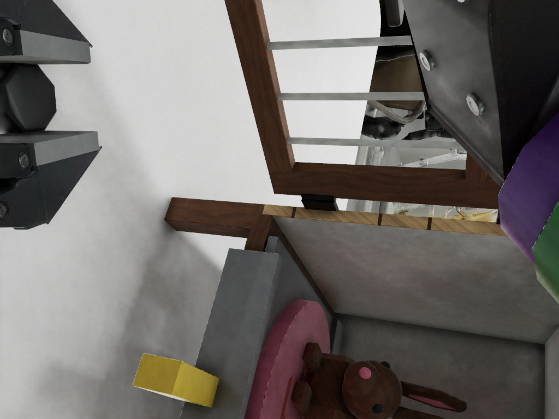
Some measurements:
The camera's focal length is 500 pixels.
Which is farther out, the spot at (x=41, y=85) or the spot at (x=250, y=330)?
That's the spot at (x=250, y=330).

Any idea how far the spot at (x=250, y=330) is from the rabbit at (x=360, y=395)?
~67 millimetres

Estimate depth: the spot at (x=205, y=88).
Roughly 295 millimetres from the viewpoint.

From where this photo was taken, how far away is the rabbit at (x=360, y=395)?
The depth is 238 millimetres.

